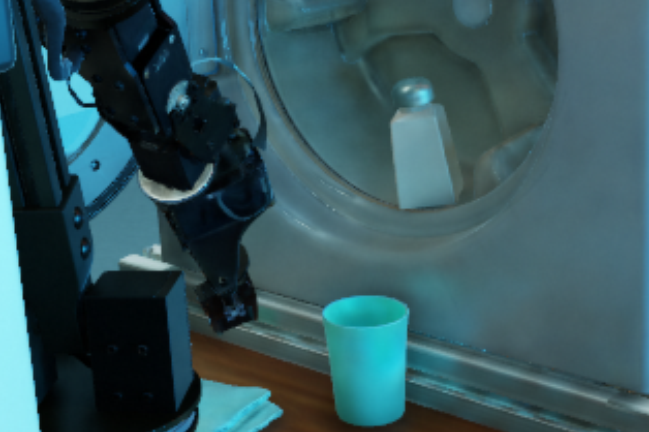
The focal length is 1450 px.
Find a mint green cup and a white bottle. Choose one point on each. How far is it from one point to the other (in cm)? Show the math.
Mint green cup: at (362, 393), depth ~ 82.8 cm
White bottle: at (418, 162), depth ~ 87.3 cm
Difference across the image ~ 13.9 cm
Depth difference = 87.3 - 82.8 = 4.5 cm
Total distance = sqrt(difference across the image**2 + depth difference**2) = sqrt(13.9**2 + 4.5**2) = 14.6 cm
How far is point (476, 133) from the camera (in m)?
0.947
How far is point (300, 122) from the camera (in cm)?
94.6
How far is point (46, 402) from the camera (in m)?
0.571
